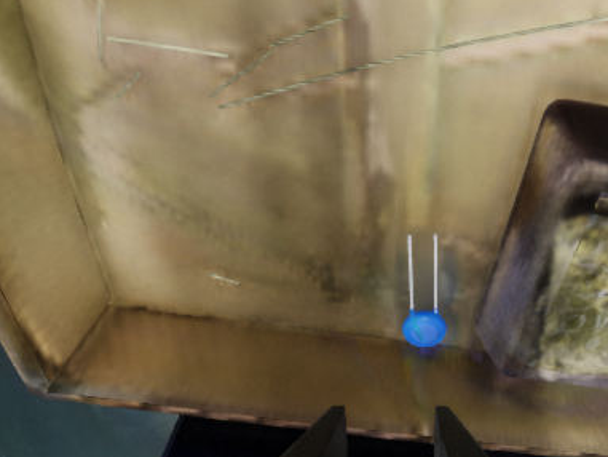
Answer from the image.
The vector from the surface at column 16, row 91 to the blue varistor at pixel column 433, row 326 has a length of 12 centimeters.
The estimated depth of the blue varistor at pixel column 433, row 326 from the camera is 16 centimeters.
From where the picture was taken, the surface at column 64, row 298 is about 16 centimeters away.
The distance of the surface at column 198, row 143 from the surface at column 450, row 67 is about 6 centimeters.
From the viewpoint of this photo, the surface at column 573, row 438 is 14 centimeters away.
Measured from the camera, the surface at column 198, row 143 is 14 centimeters away.
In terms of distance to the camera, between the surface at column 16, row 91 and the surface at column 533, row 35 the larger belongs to the surface at column 16, row 91.
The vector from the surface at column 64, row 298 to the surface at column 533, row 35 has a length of 13 centimeters.
